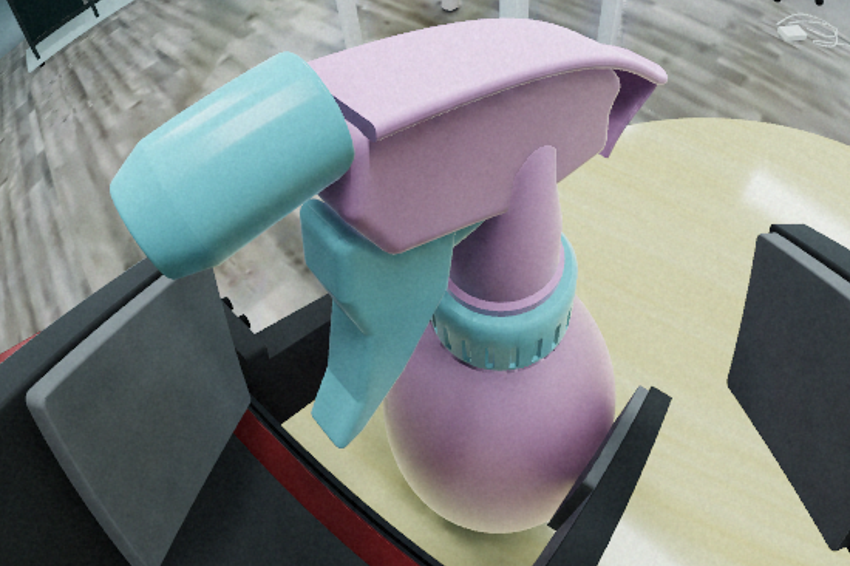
measured fingertip distance to point column 487, row 370 (mm): 27
Aim at point column 515, row 477 image vertical direction: down
claw tip to point column 533, row 291 distance (mm): 13
point column 515, row 477 offset left or right of the jaws (mm; count right as positive): 8
